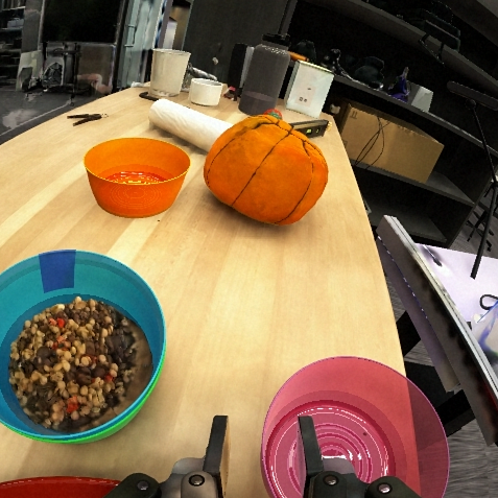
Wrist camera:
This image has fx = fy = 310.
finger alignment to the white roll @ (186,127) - 12 cm left, 22 cm up
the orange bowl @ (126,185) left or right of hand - left
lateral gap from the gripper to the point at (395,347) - 12 cm right
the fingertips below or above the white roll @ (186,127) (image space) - below
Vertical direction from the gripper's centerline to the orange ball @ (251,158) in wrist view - up
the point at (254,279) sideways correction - 1 cm left
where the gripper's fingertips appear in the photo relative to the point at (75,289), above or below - below
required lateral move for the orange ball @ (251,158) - left
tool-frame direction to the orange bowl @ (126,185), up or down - up
